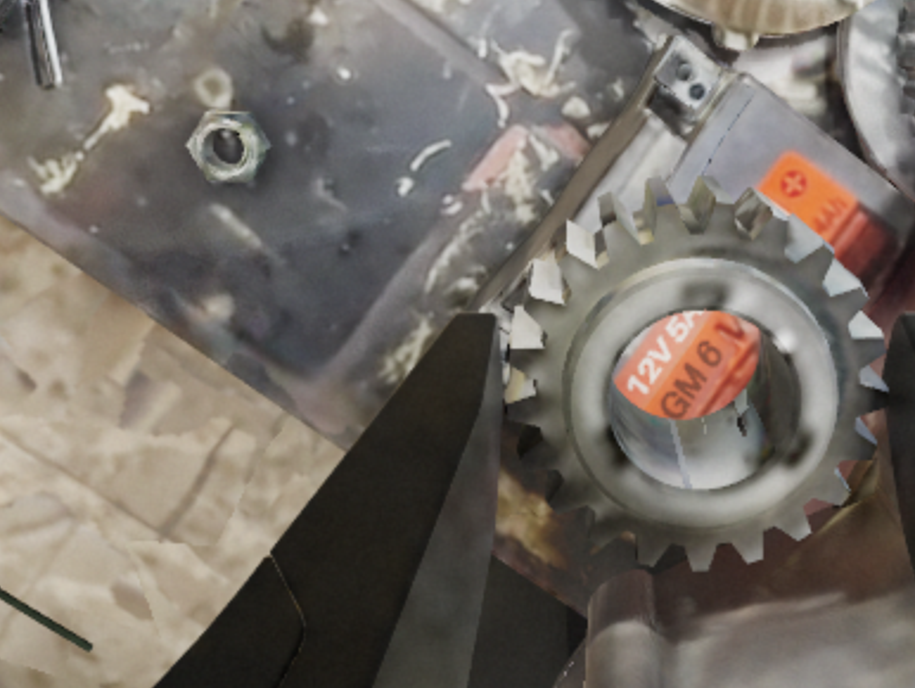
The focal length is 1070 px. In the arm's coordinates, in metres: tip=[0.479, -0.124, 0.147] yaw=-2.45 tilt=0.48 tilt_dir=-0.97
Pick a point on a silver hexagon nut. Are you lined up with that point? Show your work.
Silver hexagon nut: at (257, 141)
Spot straight below the gripper: (593, 133)
Gap right in the picture ≈ -0.098 m
Gap up in the picture ≈ -0.001 m
Picture right, in the arm's axes = (cos(yaw), sin(yaw)) = (cos(-2.45), sin(-2.45)) = (-0.770, -0.638)
Picture up, in the arm's axes = (-sin(yaw), cos(yaw)) = (0.638, -0.770)
Move = gap right × picture right + gap up × picture up = -0.098 × (-0.770, -0.638) + (-0.001) × (0.638, -0.770) = (0.075, 0.063) m
New position = tip + move = (0.479, -0.124) + (0.075, 0.063) = (0.554, -0.061) m
Distance to move = √(0.075² + 0.063²) = 0.098 m
Lined up (within 0.02 m)? 0.098 ≥ 0.02, so no
